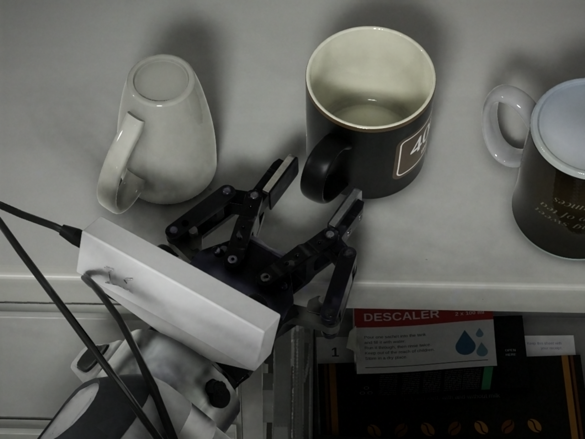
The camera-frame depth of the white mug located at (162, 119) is 1.21 metres.
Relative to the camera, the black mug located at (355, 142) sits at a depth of 1.23 metres.
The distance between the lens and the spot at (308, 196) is 1.23 metres.
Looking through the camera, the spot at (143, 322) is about 1.31 metres away.
